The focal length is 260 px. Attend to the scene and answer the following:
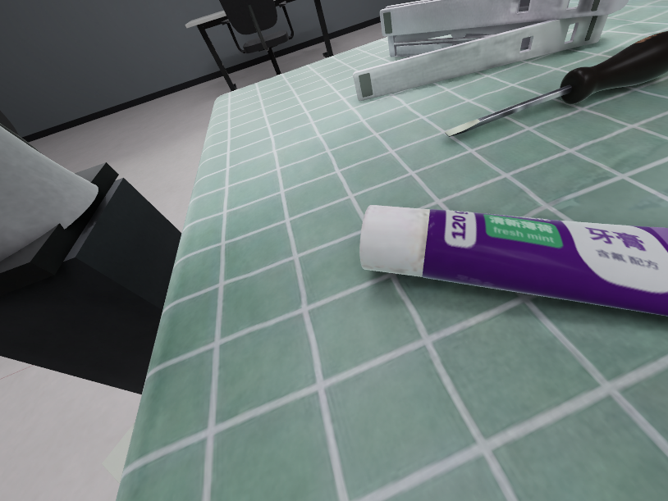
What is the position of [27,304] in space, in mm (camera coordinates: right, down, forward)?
(-255, 49, 270)

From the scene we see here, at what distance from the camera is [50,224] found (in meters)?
0.259

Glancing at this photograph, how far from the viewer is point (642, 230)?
0.298ft

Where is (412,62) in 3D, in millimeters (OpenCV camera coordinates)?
(95, -203, 274)

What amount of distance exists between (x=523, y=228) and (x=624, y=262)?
0.037 metres

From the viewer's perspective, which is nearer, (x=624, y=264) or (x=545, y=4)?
(x=624, y=264)

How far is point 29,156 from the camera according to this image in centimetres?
26.7

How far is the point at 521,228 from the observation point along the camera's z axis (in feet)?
0.309

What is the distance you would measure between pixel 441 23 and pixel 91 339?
21.42 inches

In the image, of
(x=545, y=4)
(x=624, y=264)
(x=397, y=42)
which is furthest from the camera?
(x=397, y=42)

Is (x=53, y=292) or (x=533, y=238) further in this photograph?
(x=53, y=292)

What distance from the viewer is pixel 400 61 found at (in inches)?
10.82

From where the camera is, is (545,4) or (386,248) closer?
(386,248)

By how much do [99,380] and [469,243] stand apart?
46.2 cm

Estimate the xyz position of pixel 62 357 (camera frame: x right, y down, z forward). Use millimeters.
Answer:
(-277, 118, 325)

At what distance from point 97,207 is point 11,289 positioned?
0.332 feet

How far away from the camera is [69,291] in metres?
0.270

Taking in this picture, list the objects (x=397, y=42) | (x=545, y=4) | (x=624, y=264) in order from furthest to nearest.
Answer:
(x=397, y=42), (x=545, y=4), (x=624, y=264)

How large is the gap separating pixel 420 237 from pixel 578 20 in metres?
0.338

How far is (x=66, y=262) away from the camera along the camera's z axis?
0.824 ft

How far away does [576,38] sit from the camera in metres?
0.238

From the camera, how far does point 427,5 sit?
31.0 centimetres

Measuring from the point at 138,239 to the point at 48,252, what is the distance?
8.5cm
